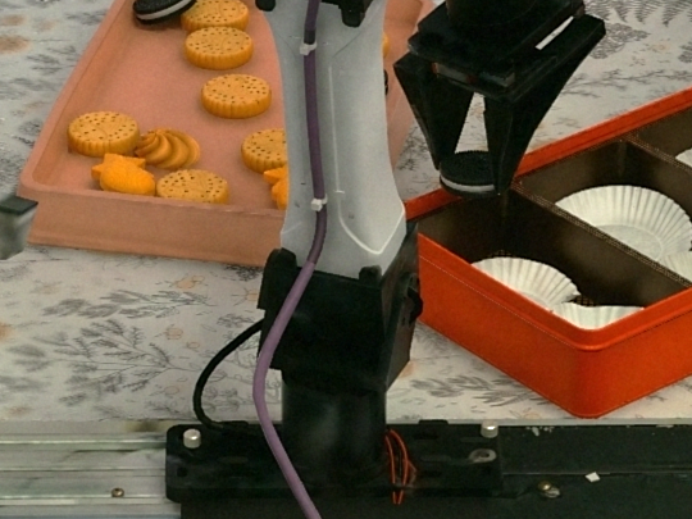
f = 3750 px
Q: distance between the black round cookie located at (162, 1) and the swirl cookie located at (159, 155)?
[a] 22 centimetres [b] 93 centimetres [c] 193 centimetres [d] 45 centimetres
[a]
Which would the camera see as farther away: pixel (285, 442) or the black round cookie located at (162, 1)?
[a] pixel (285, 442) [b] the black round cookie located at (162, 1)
[b]
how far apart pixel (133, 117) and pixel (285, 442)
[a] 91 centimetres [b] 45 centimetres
[b]
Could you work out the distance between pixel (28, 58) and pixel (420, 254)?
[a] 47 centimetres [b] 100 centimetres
[a]
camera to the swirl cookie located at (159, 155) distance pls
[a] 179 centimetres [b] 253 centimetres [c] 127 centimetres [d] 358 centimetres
[b]
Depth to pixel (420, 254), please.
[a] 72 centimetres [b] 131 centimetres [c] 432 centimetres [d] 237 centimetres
[d]
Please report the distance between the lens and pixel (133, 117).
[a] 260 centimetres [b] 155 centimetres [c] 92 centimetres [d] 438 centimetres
[a]
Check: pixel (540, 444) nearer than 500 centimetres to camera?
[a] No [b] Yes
[b]
